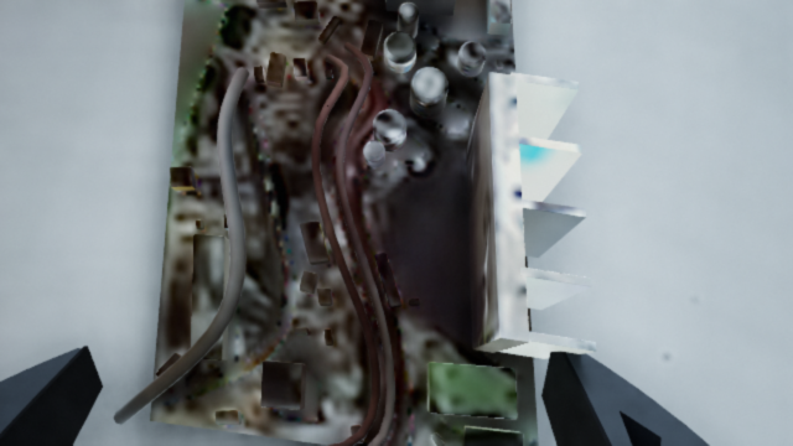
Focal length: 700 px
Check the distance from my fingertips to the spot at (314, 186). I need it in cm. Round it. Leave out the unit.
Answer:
4
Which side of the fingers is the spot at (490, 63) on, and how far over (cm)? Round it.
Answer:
right by 3
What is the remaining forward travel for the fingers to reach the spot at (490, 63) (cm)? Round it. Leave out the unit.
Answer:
6
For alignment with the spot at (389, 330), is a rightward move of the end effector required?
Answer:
yep
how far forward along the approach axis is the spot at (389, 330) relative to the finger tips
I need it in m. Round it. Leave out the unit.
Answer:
0.02
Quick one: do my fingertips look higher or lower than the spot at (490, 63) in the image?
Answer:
lower
